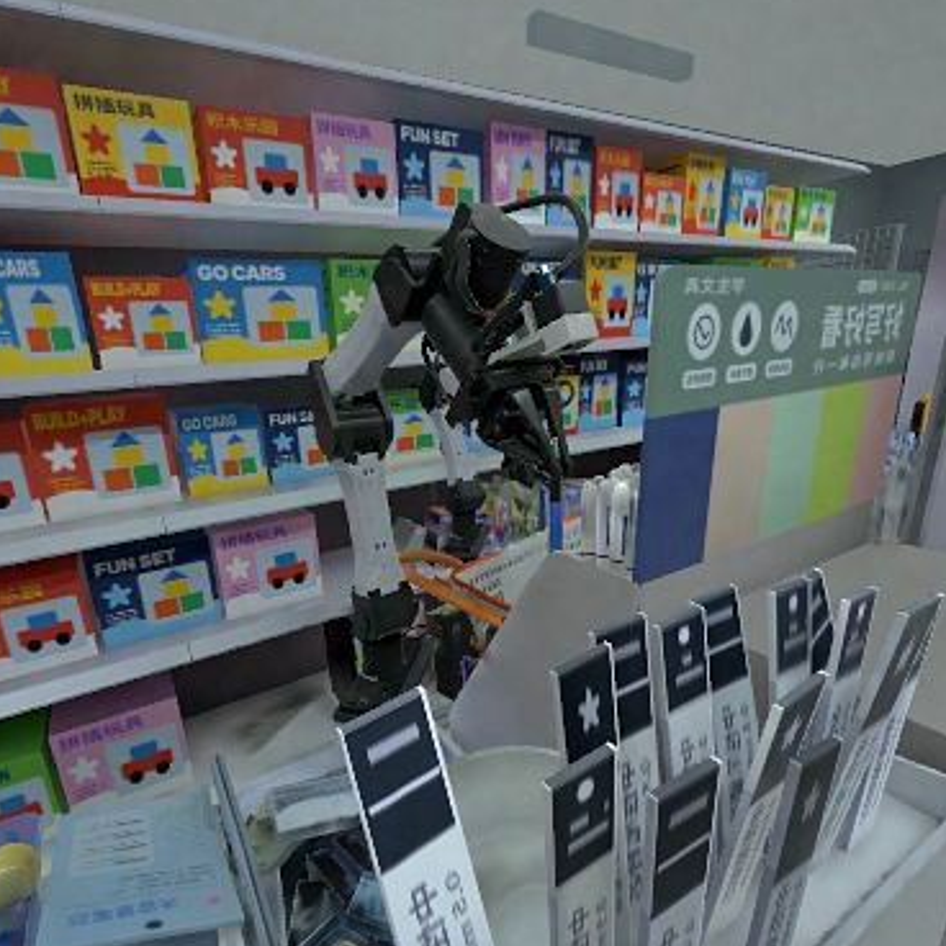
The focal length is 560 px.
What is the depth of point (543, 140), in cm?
162.9
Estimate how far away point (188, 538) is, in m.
1.43
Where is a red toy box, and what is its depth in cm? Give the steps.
Position in the image: (101, 456)
Endpoints: (91, 396), (112, 514)
Span in the image = sqrt((112 - 91)^2 + (514 - 396)^2) = 120 px
True span: about 27.8 cm
Depth = focal length * true span / span in the image = 560 * 27.8 / 120 = 129.7 cm
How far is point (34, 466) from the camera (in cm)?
128.9
